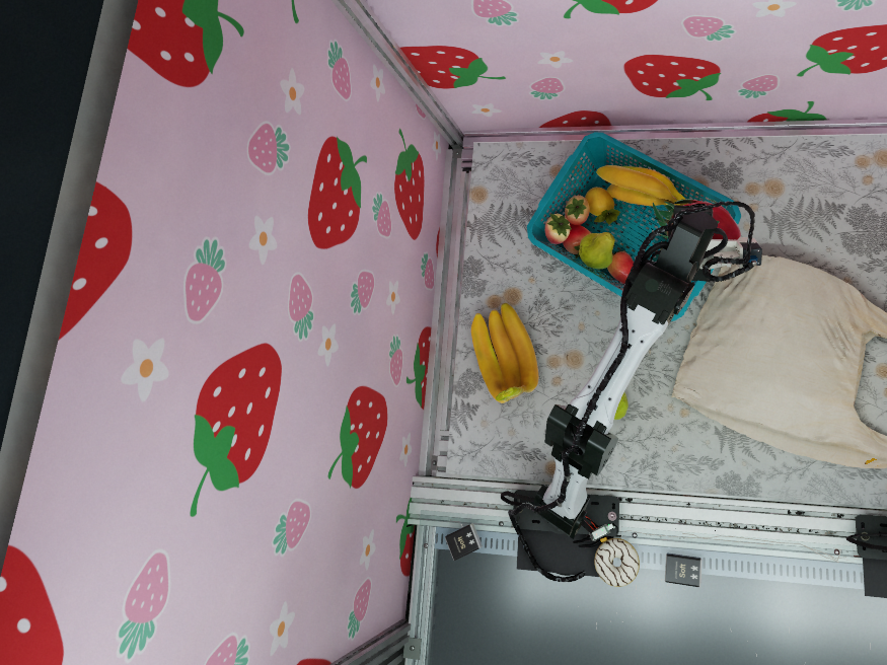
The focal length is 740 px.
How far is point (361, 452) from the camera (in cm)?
124.9
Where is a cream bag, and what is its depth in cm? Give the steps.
Pixel: (791, 338)
Endpoints: (791, 453), (853, 286)
Span in the image = √((853 − 791)² + (453 − 286)²) = 178 px
Real span ≈ 32.5 cm
Depth = focal length × real span / span in the image = 740 × 32.5 / 178 = 135.1 cm
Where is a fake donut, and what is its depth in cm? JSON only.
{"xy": [626, 556], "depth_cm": 133.9}
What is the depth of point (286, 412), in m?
1.015
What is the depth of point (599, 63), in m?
1.362
